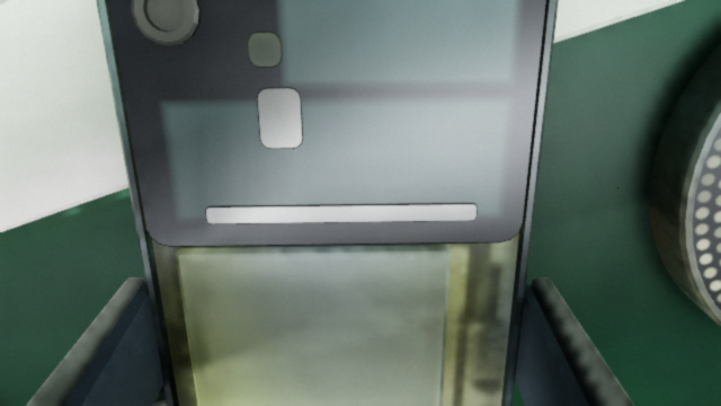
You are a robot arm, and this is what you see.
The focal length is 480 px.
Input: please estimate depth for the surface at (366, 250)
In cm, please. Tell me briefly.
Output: Maybe 9.6 cm.
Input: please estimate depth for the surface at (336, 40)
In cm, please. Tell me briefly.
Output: Maybe 8.2 cm.
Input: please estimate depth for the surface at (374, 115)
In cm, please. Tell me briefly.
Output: Maybe 8.7 cm.
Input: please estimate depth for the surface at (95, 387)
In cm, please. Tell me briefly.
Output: Maybe 7.8 cm.
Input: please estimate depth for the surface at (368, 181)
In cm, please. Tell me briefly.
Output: Maybe 9.1 cm.
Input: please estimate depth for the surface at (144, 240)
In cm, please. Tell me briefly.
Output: Maybe 9.4 cm.
